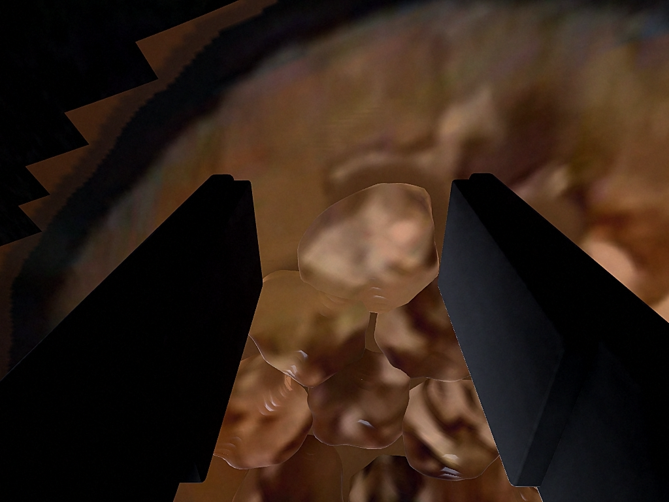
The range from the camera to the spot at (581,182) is 9 centimetres.
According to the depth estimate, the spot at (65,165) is 9 centimetres from the camera.
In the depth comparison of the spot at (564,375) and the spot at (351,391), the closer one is the spot at (564,375).
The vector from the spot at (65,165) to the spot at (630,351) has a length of 10 centimetres.
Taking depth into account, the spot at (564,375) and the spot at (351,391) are 7 centimetres apart.
